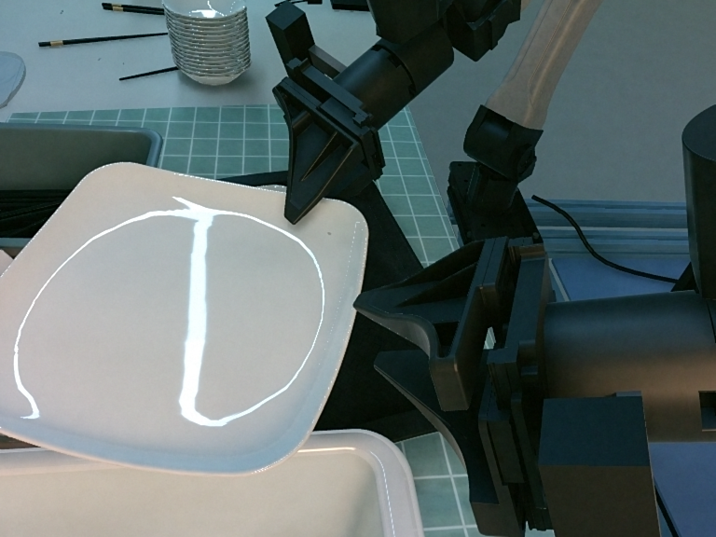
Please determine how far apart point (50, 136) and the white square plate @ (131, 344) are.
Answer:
18.9 inches
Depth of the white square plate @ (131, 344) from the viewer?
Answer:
15.3 inches
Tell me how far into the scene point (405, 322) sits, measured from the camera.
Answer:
10.2 inches
